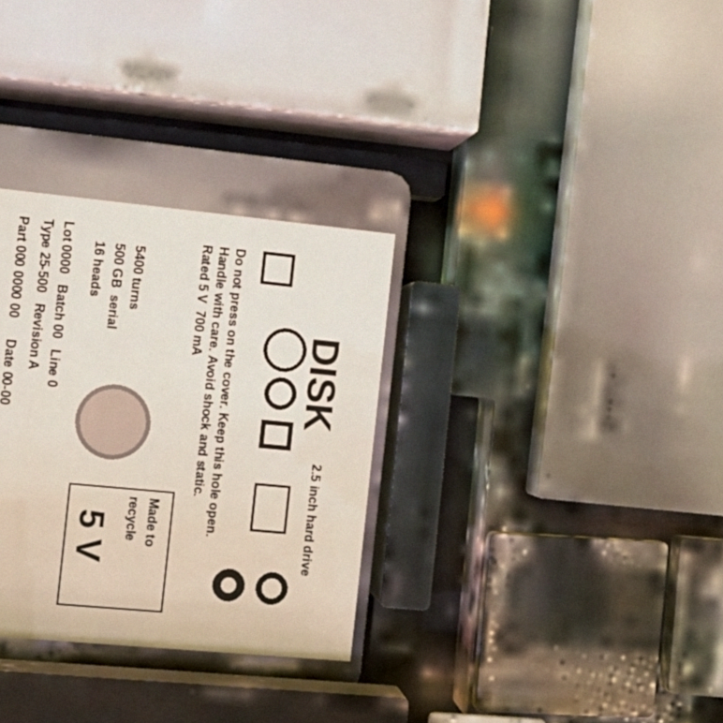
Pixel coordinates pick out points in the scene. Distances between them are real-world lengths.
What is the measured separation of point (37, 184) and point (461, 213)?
5.6cm

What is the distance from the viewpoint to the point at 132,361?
0.519 feet

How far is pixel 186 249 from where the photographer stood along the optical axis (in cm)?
15.9

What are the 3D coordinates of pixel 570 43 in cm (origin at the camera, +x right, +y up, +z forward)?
(2.9, 4.4, 17.0)

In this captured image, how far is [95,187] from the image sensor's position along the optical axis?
15.8cm

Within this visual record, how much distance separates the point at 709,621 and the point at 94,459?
86 millimetres

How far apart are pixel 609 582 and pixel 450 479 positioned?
1.03 inches

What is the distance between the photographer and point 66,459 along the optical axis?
0.515 ft

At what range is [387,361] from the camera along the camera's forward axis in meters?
0.16

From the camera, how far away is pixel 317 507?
162mm

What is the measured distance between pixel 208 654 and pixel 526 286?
0.07 m

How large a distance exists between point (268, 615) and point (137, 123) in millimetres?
68

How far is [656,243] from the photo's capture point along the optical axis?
16.4 cm

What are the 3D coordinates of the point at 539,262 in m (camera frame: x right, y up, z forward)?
(0.024, 0.014, 0.169)

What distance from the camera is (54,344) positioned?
0.16 metres

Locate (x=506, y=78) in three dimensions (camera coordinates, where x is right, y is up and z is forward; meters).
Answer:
(0.020, 0.039, 0.169)

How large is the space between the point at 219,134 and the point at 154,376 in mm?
35

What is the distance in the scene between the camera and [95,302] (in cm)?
15.8
